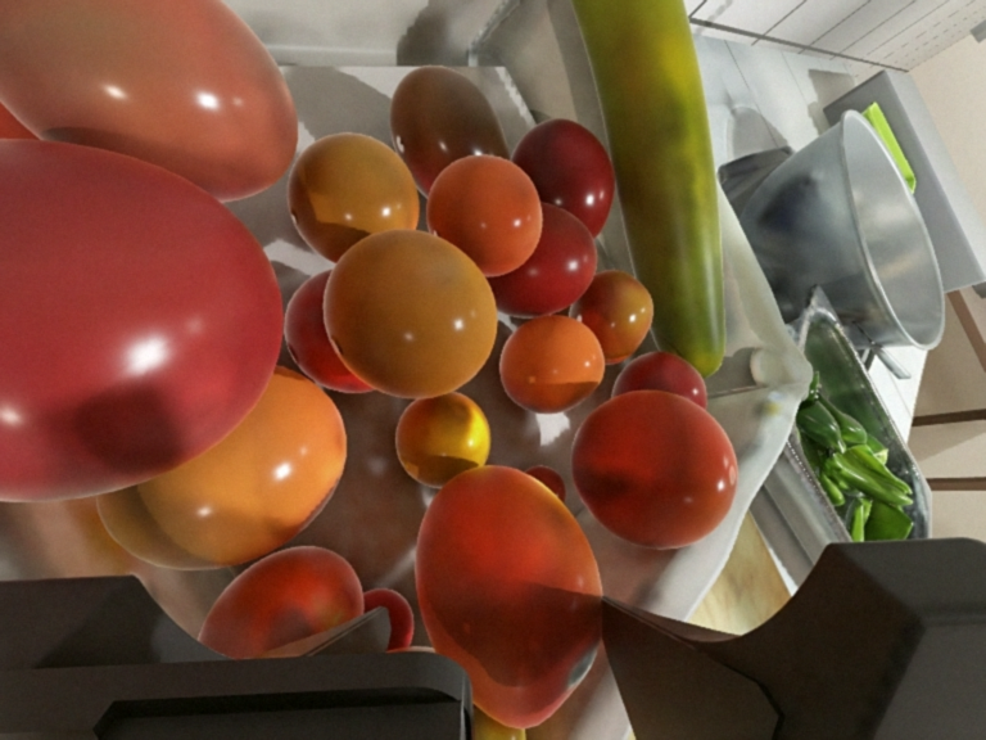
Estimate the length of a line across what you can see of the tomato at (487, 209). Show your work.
True size ≈ 5.3 cm
Opposite edges: (440, 173), (535, 247)
Size in pixels = √((535 - 440)² + (247 - 173)²) = 120 px
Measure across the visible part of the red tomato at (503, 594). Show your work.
True size ≈ 6.1 cm
Opposite edges: (434, 647), (583, 535)
Size in pixels = √((583 - 434)² + (647 - 535)²) = 186 px
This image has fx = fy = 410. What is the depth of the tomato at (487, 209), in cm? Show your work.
Depth = focal length · true size / size in pixels = 410 · 5.3 / 120 = 18.1 cm
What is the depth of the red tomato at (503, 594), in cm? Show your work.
Depth = focal length · true size / size in pixels = 410 · 6.1 / 186 = 13.4 cm
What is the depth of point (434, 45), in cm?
32.4
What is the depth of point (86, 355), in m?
0.067
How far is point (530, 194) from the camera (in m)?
0.182
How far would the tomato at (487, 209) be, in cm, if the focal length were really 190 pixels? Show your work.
Depth = focal length · true size / size in pixels = 190 · 5.3 / 120 = 8.4 cm
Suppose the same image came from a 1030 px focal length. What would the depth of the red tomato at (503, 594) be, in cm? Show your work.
Depth = focal length · true size / size in pixels = 1030 · 6.1 / 186 = 33.8 cm
